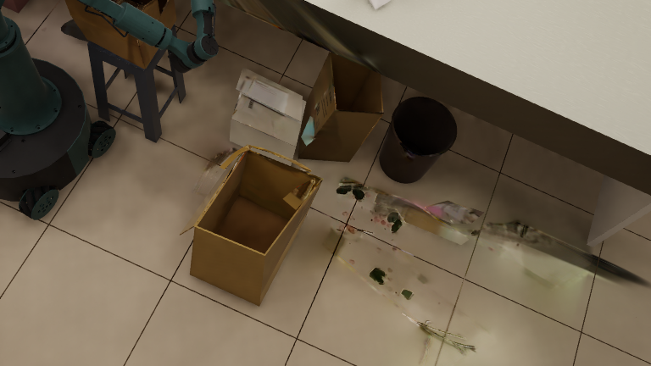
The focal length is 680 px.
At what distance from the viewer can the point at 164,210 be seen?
2.629 metres

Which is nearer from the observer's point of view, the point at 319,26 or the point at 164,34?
the point at 164,34

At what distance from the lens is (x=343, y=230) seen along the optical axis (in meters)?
2.715

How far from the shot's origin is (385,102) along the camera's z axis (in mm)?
2994

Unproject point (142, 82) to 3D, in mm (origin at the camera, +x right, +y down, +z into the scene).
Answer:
(-638, -351, 2380)

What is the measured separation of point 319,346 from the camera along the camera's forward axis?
251.1 cm

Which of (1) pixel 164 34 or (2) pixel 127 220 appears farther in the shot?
(2) pixel 127 220

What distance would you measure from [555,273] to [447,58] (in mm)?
1190

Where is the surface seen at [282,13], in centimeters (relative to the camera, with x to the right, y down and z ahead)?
(-13.5, -53.8, 215.6)

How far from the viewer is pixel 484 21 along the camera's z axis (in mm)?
2142

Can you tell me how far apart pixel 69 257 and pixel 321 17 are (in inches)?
50.31

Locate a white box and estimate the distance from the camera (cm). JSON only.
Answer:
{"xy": [272, 116], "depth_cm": 265.1}

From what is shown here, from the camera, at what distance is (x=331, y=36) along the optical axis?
2.156m

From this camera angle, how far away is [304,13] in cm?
211.2

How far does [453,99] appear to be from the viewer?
2183 millimetres

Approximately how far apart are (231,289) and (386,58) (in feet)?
3.299

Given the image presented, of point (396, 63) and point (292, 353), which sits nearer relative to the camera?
point (396, 63)

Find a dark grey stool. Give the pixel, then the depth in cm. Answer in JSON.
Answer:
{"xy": [147, 118], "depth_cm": 258.6}

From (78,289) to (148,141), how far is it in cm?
64.5

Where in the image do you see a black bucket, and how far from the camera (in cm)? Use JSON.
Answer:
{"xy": [425, 142], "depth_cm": 286.8}
